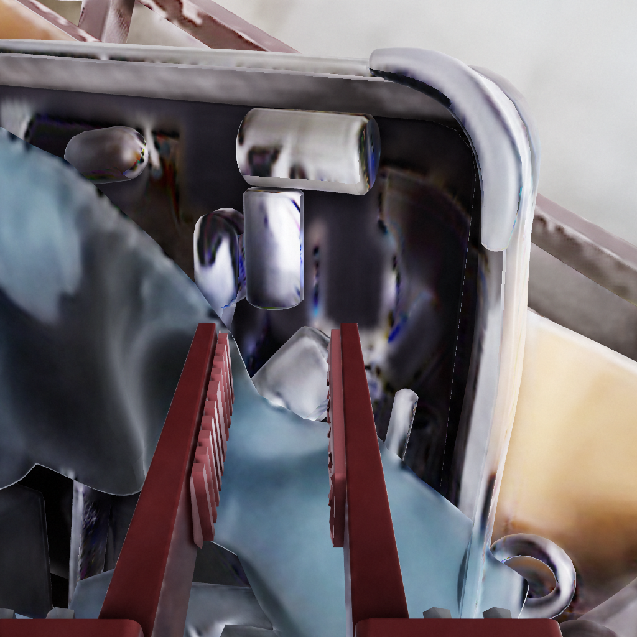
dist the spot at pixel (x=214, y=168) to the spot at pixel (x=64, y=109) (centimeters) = 6.6
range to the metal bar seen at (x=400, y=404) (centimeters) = 18.8
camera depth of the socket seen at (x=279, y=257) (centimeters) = 19.5
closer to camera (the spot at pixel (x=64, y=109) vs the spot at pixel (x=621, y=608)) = spot at pixel (x=621, y=608)
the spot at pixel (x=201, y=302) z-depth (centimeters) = 20.9
